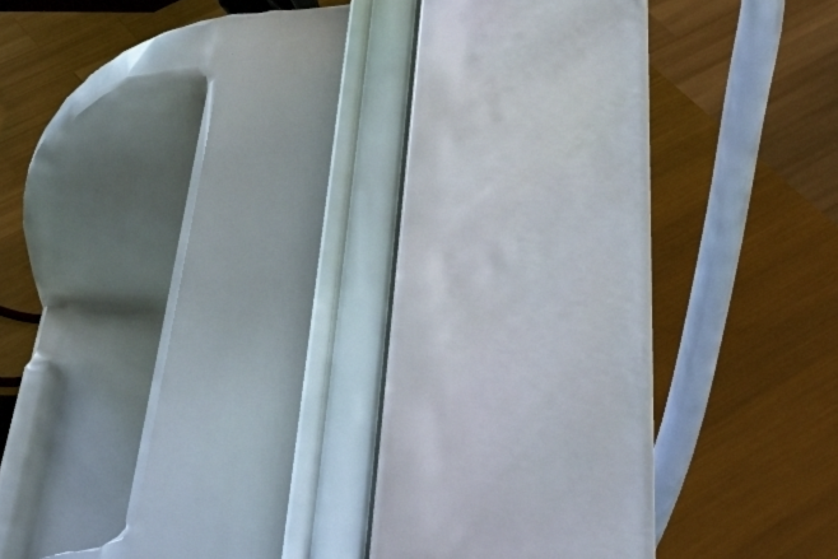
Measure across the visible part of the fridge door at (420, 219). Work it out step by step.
Actual size ≈ 25.8 cm
Edges: (28, 171), (738, 259)
Size in pixels = √((738 − 28)² + (259 − 171)²) = 715 px
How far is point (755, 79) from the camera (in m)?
0.726
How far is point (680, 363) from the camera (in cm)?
85.3
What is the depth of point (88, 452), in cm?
74.5
